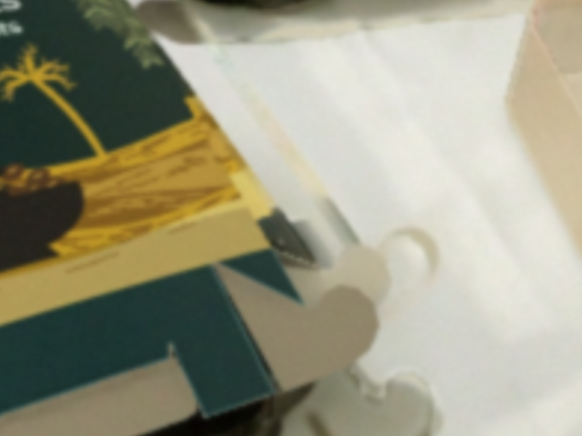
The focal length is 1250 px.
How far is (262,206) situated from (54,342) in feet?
0.279

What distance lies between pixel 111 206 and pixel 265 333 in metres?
0.059

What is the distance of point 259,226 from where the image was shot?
1.257 ft

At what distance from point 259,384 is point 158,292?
38mm

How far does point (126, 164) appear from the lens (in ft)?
1.237

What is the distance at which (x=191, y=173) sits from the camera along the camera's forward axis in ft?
1.257

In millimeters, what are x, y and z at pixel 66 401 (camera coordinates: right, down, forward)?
(-59, 48, 327)

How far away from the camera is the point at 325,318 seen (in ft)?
1.209

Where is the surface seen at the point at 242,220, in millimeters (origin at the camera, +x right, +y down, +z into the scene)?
(-15, 1, 379)

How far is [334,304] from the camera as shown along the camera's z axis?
37.2 cm

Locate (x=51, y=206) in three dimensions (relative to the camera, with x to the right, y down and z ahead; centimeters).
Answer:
(-6.9, -0.3, 35.9)

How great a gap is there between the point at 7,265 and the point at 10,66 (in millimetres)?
74

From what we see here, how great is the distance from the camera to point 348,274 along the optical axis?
1.260ft

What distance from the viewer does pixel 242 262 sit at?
0.370 meters

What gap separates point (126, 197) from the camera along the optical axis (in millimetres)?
370

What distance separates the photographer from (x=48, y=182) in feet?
1.194
